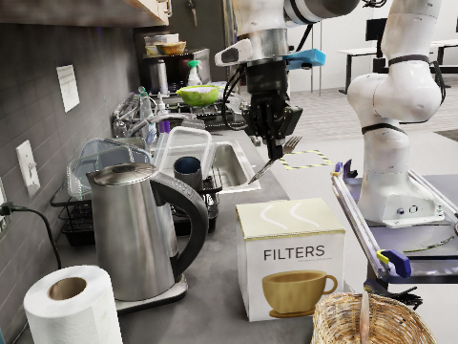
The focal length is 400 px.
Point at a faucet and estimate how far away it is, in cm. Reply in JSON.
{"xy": [119, 127], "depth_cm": 134.8}
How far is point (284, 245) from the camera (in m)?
0.610
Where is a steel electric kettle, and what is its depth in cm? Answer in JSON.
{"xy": [149, 273], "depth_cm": 69.5}
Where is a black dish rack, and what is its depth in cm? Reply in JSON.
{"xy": [75, 237], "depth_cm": 92.6}
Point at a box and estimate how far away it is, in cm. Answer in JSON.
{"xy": [291, 262], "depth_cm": 62.0}
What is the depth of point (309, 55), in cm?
70.6
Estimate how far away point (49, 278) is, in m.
0.456
